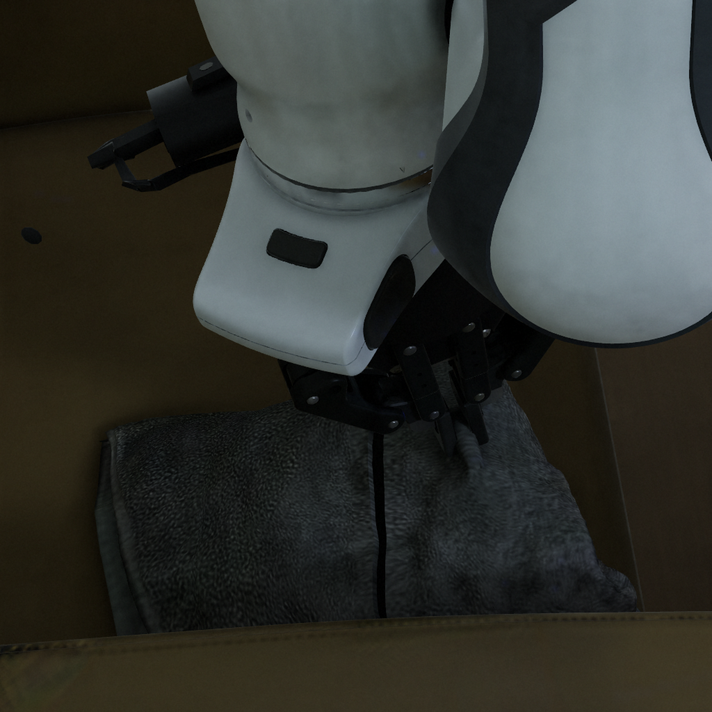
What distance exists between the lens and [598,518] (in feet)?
2.956

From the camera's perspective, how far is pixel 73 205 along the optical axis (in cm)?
107.0

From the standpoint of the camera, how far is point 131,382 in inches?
37.93

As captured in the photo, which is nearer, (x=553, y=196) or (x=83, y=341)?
(x=553, y=196)

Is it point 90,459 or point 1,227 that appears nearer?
point 90,459

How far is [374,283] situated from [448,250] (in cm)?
8.9

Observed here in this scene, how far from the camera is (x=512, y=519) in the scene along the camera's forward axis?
0.711 meters

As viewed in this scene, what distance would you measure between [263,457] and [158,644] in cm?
20.4

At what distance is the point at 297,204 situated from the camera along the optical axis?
0.535 m

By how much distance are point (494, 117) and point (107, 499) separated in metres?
0.553

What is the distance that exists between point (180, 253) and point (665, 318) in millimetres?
637

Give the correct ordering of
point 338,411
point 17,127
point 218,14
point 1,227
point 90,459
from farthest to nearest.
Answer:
point 17,127, point 1,227, point 90,459, point 338,411, point 218,14

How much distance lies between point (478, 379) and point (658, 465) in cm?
84.5

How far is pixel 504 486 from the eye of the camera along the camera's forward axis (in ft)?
2.342

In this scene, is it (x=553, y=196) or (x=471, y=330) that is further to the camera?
(x=471, y=330)

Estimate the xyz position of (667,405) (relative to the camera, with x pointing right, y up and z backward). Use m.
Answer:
(0.300, -0.047, -1.523)

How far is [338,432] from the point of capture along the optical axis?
782 millimetres

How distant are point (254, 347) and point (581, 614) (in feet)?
0.576

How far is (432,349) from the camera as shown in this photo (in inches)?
25.62

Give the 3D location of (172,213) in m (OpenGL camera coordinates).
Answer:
(-0.122, 0.095, -1.049)

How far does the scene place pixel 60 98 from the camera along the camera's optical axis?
1142mm

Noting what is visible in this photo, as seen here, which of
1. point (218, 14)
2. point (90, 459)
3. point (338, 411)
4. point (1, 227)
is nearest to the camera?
point (218, 14)

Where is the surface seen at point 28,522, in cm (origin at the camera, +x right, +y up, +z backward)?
(-19.0, -9.6, -91.7)
